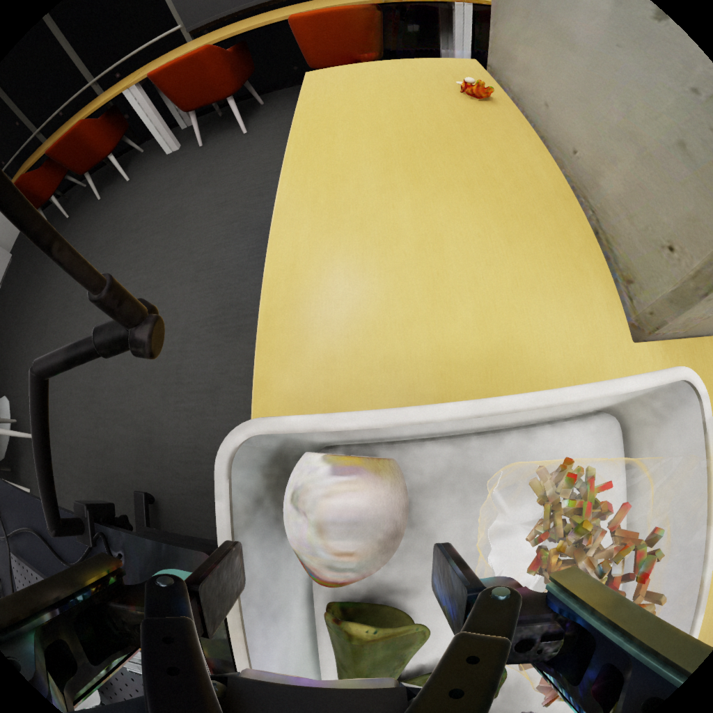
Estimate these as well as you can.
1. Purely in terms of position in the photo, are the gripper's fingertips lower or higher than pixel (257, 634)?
higher
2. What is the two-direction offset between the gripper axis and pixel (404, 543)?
1.6 in right / 1.3 in down
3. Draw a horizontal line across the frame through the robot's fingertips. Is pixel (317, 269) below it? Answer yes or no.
no
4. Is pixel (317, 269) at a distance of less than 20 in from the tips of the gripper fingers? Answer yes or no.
yes
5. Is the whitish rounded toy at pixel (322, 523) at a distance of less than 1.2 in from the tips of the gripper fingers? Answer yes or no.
yes
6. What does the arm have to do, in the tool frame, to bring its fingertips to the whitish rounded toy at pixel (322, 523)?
0.2 in left / 0.6 in up / 0.2 in forward
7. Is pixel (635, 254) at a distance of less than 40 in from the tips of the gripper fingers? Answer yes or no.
yes
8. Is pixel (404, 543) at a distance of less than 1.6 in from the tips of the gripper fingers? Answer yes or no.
no
